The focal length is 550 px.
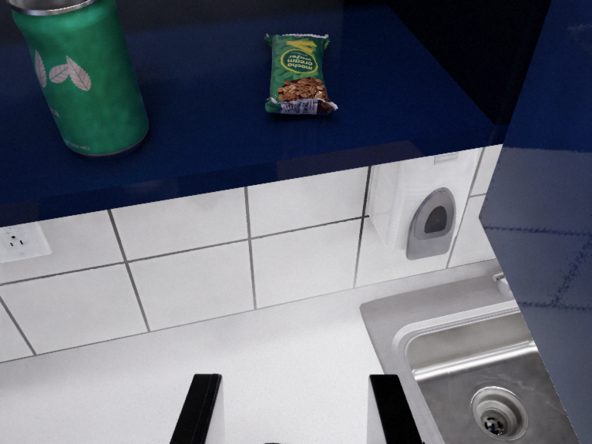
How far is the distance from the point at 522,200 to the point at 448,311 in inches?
28.97

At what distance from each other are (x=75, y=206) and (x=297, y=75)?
0.17 m

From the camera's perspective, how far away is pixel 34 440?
87.8cm

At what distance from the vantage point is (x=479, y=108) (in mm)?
406

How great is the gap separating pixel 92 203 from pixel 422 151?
227 mm

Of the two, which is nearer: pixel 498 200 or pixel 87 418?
pixel 498 200

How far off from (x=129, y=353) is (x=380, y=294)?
19.30 inches

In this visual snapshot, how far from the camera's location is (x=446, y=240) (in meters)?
0.87

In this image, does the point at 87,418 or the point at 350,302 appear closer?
the point at 87,418

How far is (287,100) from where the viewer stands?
375 mm

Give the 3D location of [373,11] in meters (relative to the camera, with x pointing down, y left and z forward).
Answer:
(-0.202, -0.074, 0.523)

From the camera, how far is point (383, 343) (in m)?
1.00

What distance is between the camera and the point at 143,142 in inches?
14.75

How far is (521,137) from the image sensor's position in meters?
0.35

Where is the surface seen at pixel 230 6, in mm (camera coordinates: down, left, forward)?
(-208, 64, 528)

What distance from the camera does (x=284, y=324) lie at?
1.04 meters

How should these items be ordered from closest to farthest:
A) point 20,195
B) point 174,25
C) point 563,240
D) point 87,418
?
1. point 563,240
2. point 20,195
3. point 174,25
4. point 87,418
